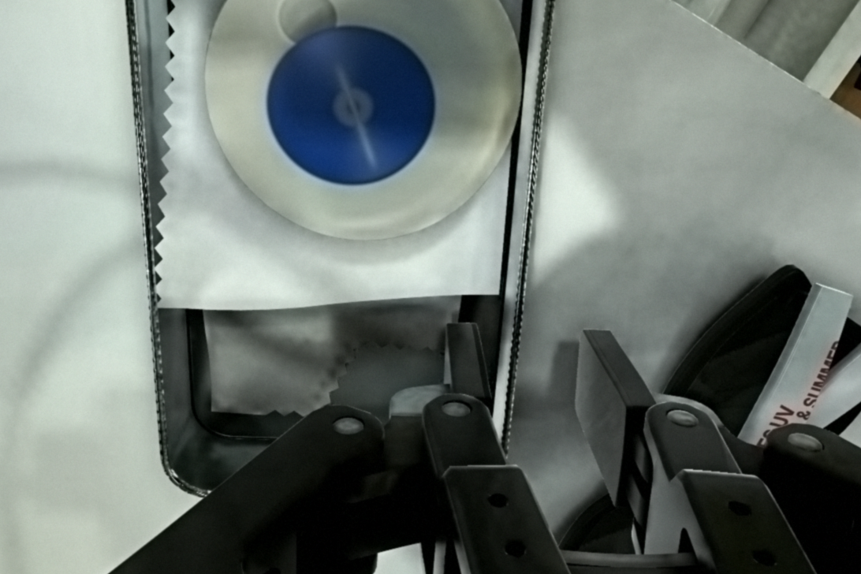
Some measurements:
Your fingertips get to point (85, 324) if you move the hand 4 in left, 0 in up and 1 in forward.
Relative to my fingers, point (792, 313) is on my right.
